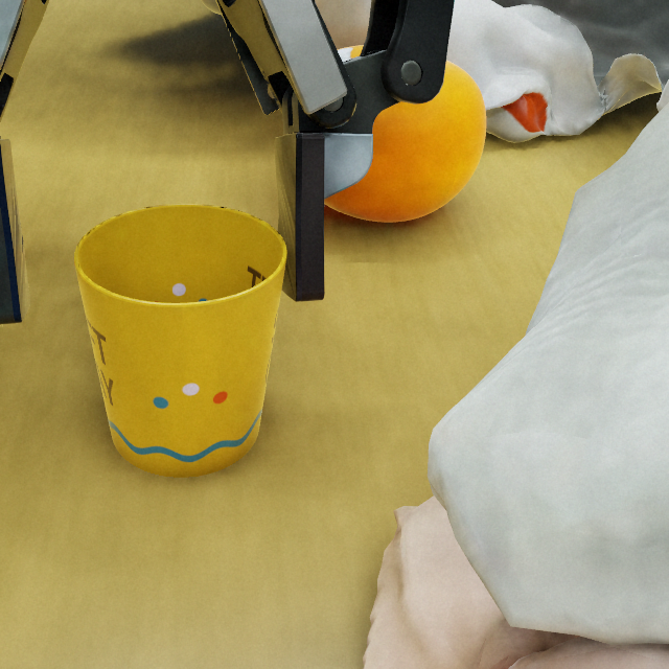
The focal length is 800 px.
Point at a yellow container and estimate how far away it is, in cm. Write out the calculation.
Pixel: (195, 293)
Opposite edges: (169, 204), (225, 467)
Apparent span = √((225 - 169)² + (467 - 204)²) = 269 px
Real span ≈ 6.5 cm
Depth = focal length × real span / apparent span = 800 × 6.5 / 269 = 19.3 cm
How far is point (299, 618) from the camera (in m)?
0.16
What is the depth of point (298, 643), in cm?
15.6
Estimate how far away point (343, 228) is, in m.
0.30
